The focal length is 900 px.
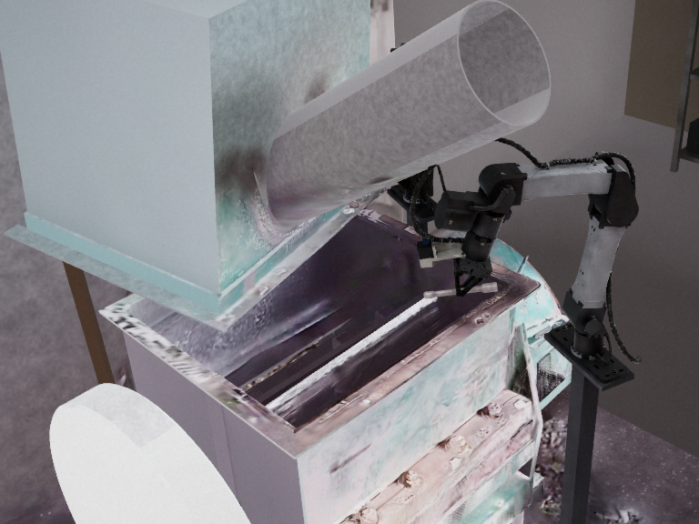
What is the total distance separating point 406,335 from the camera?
199.8 centimetres

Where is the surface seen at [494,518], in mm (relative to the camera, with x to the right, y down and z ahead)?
(330, 582, 2041)

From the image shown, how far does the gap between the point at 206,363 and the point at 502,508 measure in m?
0.77

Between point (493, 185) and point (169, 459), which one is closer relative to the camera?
point (169, 459)

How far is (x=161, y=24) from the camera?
5.254ft

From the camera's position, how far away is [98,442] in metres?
1.67

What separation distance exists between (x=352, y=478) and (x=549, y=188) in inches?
26.20

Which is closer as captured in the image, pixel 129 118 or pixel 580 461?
pixel 129 118

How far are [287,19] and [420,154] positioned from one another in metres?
0.40

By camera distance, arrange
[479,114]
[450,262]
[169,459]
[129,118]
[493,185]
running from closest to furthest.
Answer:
[479,114] → [169,459] → [493,185] → [129,118] → [450,262]

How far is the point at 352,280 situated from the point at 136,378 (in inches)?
24.12

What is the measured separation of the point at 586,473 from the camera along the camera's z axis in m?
2.14

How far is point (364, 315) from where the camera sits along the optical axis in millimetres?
2330

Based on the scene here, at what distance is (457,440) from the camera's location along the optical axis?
6.076 ft

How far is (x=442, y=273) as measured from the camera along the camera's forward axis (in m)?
2.04

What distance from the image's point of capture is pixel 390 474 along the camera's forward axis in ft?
5.94

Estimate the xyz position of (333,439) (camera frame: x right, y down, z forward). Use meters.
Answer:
(-0.029, 0.322, 1.628)
